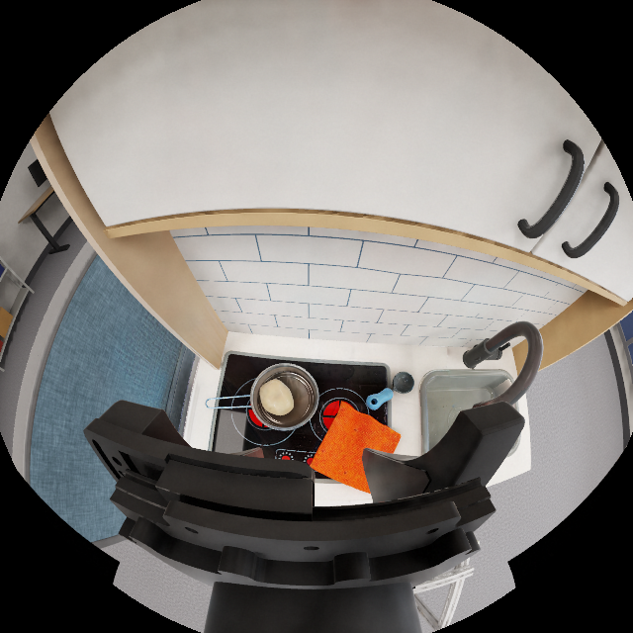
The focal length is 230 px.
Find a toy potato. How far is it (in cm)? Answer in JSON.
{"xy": [278, 397], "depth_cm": 30.1}
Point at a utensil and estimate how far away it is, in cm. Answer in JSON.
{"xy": [406, 380], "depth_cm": 35.2}
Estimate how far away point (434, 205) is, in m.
0.094
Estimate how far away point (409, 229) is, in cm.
11.1
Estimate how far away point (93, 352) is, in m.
0.197
